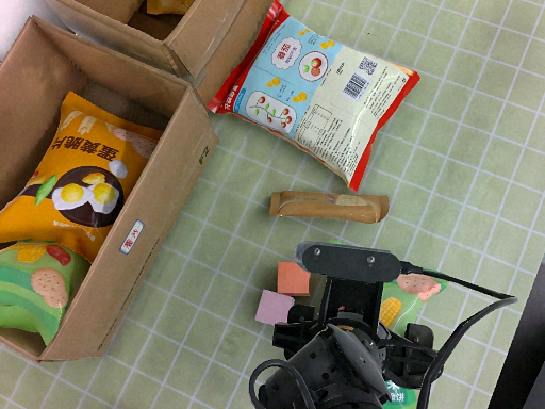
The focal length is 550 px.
Q: Which is the more distant of the spot at <399, 304> and the spot at <175, 389>? Format: JSON
A: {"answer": "spot at <175, 389>"}
Q: Which is the more distant of the spot at <83, 329> and the spot at <282, 250>? Format: JSON
A: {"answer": "spot at <282, 250>"}
Q: How far from the camera would you say the brown wrapped snack bar near <357, 212> is (cm)? Format: JSON
A: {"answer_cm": 62.5}
Q: distance from camera to the spot at <60, 377> (cm)? Format: JSON
A: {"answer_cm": 65.4}
Q: depth of the spot at <374, 87>
Report lengths in cm. Format: JSON
A: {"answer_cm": 64.5}
